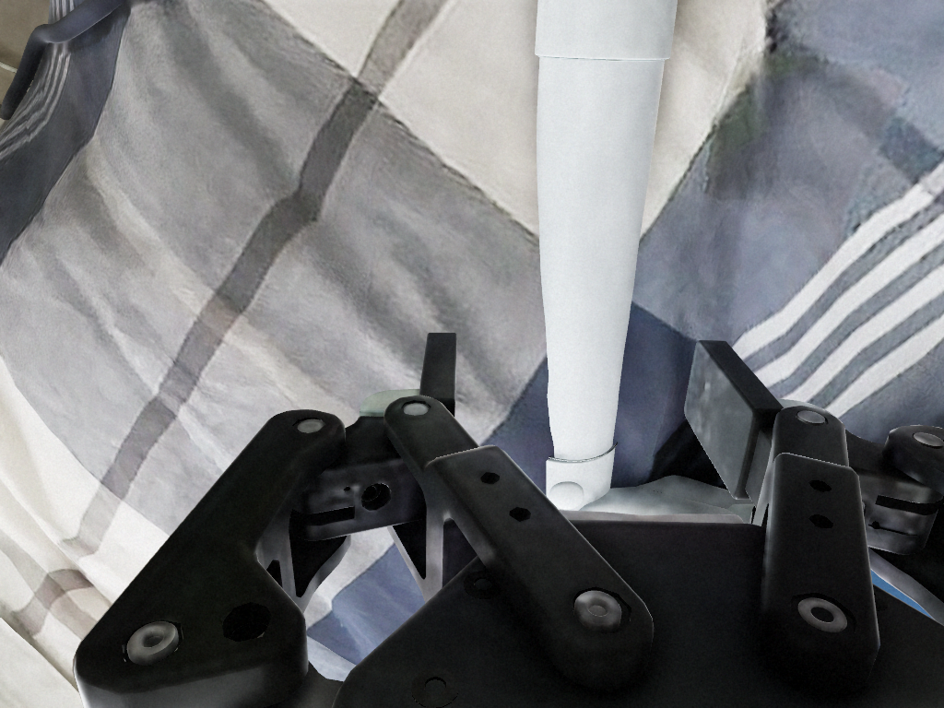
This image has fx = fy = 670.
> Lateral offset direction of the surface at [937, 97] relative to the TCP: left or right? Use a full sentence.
Relative to the end effector, the surface at [937, 97] falls on the right.
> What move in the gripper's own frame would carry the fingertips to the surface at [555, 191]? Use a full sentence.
To land the fingertips on the surface at [555, 191], translate the gripper 6 mm left, 43 mm up and 7 mm forward.
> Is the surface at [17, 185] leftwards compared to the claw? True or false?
true
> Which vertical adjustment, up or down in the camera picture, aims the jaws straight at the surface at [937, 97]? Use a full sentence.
Per the wrist feed, pointing the jaws at the surface at [937, 97] needs a move up.
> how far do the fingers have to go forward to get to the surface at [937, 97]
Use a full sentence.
Along where the gripper points, the separation between its tips and the surface at [937, 97] is 16 mm.
